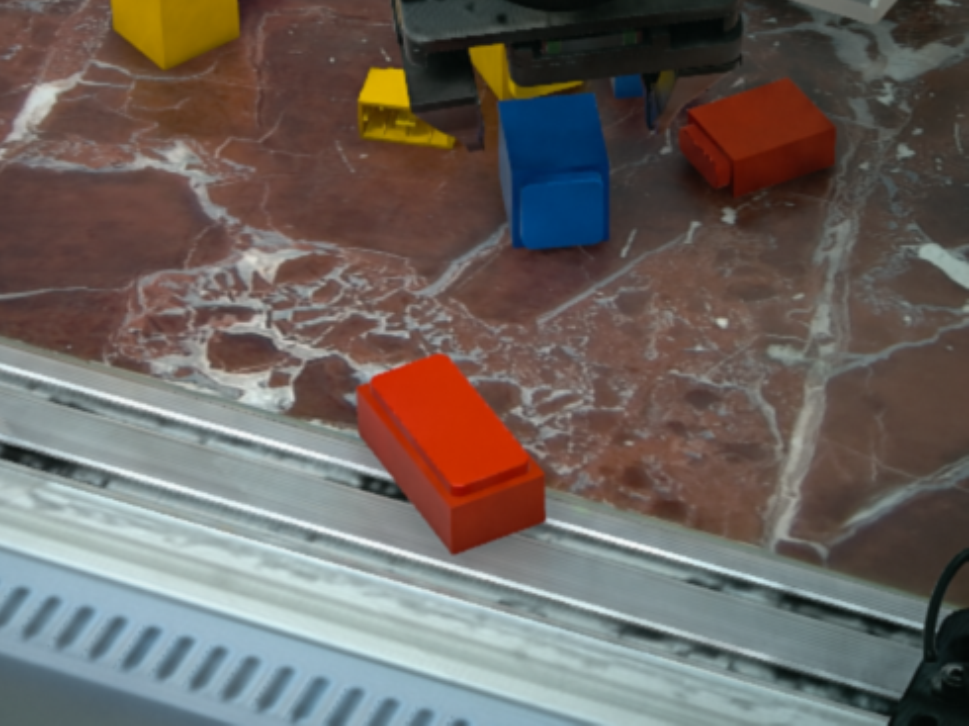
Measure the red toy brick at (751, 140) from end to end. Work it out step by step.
Real size ≈ 4.7 cm
Edge pixels: (690, 161), (824, 116)
Apparent size = √((824 − 690)² + (161 − 116)²) = 141 px
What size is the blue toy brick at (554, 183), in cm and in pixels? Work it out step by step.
Real size ≈ 5.1 cm
Edge pixels: (548, 97), (560, 246)
Apparent size = √((560 − 548)² + (246 − 97)²) = 149 px
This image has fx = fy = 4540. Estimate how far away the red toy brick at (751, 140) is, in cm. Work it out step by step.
Distance = focal length × real size ÷ apparent size = 4540 × 4.7 ÷ 141 = 151.3 cm
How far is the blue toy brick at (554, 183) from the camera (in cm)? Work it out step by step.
Distance = focal length × real size ÷ apparent size = 4540 × 5.1 ÷ 149 = 155.4 cm
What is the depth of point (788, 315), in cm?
144.1
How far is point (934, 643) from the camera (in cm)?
128.9
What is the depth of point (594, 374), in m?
1.42
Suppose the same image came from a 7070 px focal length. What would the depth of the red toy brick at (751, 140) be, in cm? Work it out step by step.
Distance = focal length × real size ÷ apparent size = 7070 × 4.7 ÷ 141 = 235.7 cm
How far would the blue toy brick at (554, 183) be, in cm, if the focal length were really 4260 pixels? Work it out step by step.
Distance = focal length × real size ÷ apparent size = 4260 × 5.1 ÷ 149 = 145.8 cm
